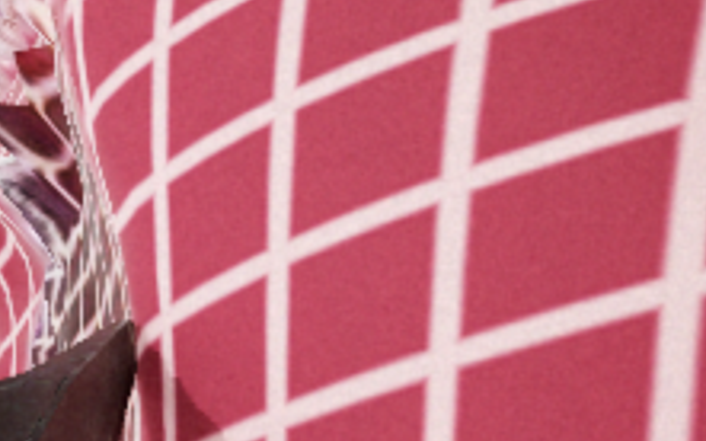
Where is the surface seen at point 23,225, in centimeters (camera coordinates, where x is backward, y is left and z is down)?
(-22.1, 9.1, 0.1)

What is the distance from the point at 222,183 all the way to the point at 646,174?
0.06 m

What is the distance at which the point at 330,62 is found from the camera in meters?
0.11

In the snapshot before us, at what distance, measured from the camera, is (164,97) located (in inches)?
4.95

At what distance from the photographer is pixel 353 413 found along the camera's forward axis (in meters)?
0.10

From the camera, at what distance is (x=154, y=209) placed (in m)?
0.12

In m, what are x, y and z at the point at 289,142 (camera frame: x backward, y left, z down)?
(-0.114, 0.009, -0.011)

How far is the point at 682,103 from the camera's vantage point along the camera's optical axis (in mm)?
102

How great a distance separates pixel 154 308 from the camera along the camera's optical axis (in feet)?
0.41

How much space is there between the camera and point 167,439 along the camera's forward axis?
0.12 metres

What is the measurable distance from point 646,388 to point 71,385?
2.59 inches

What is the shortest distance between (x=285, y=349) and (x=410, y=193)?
0.03 m

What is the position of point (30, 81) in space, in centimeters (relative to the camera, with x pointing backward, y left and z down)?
(-19.1, 7.8, -3.3)

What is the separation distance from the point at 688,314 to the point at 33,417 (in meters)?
0.07

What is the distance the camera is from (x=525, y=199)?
0.10m

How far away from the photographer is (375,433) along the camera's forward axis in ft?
0.33

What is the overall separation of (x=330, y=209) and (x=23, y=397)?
45 mm
